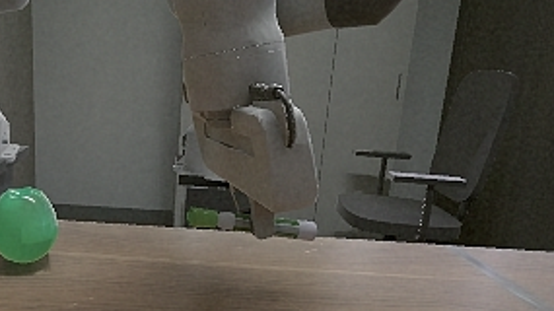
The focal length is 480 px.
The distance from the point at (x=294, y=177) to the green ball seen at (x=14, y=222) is 272 millimeters.
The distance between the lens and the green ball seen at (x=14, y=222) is 414 millimeters.
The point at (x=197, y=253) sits 545 millimeters from the camera.
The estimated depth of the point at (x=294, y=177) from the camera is 353 millimeters.
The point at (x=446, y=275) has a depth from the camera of 595 millimeters.
